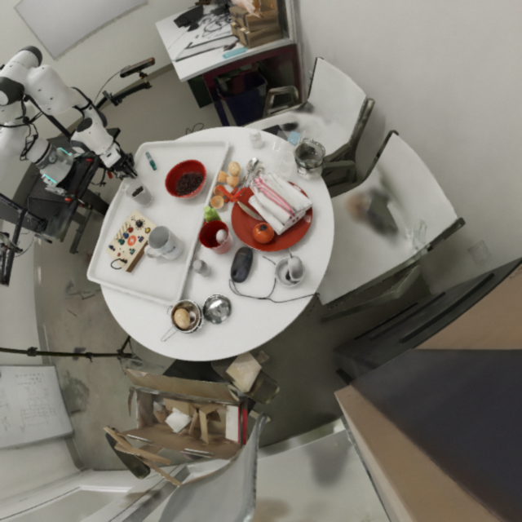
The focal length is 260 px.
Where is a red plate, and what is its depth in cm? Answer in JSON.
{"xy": [241, 223], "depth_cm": 81.0}
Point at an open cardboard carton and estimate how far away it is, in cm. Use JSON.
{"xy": [152, 409], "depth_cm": 91.6}
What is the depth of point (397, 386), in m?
0.294
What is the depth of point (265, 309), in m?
0.735
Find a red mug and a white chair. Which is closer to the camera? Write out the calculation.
Red mug: pixel (209, 237), depth ≈ 80.7 cm
White chair: pixel (383, 223), depth ≈ 102.6 cm
Depths: 80.7 < 102.6
Answer: red mug
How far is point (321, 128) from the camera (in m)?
1.232
